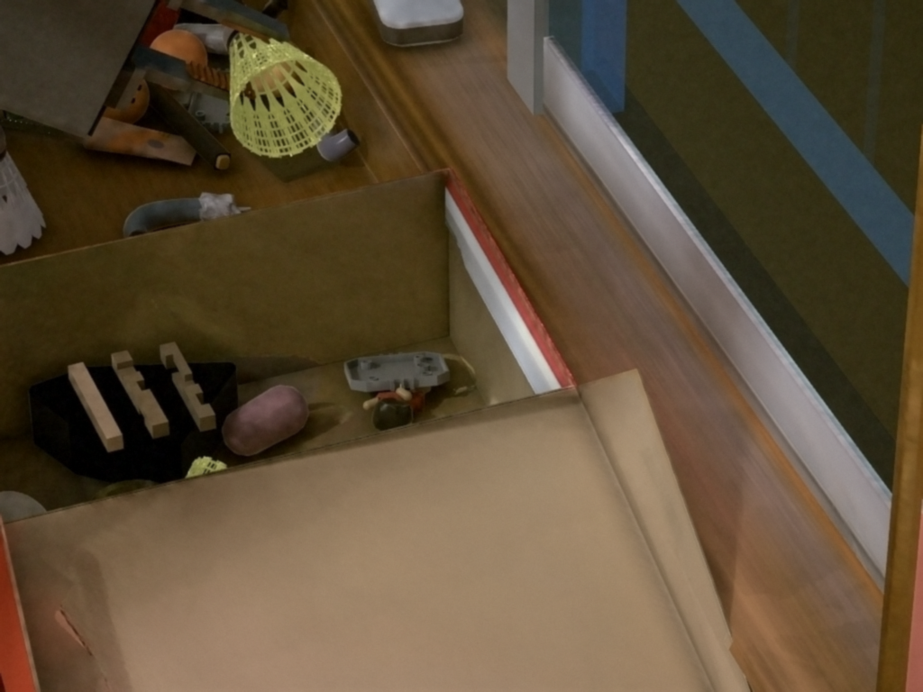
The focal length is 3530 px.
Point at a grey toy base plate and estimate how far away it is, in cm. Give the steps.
Position in the image: (356, 368)
Opposite edges: (346, 376), (447, 367)
Span in the image = sqrt((447 - 346)^2 + (376 - 367)^2) = 101 px
Actual span: about 5.8 cm
Depth = focal length * actual span / span in the image = 3530 * 5.8 / 101 = 202.7 cm
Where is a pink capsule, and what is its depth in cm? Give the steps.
Position in the image: (270, 410)
Opposite edges: (226, 444), (304, 398)
Span in the image = sqrt((304 - 226)^2 + (444 - 398)^2) = 91 px
Actual span: about 5.1 cm
Depth = focal length * actual span / span in the image = 3530 * 5.1 / 91 = 197.8 cm
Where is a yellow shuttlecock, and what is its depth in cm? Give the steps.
Position in the image: (250, 48)
Opposite edges: (280, 42), (290, 155)
Span in the image = sqrt((290 - 280)^2 + (155 - 42)^2) = 113 px
Actual span: about 6.0 cm
Depth = focal length * actual span / span in the image = 3530 * 6.0 / 113 = 187.4 cm
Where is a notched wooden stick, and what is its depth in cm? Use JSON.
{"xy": [152, 421], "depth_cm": 189.8}
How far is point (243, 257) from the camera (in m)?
1.957
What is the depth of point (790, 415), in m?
1.781
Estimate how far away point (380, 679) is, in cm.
168.9
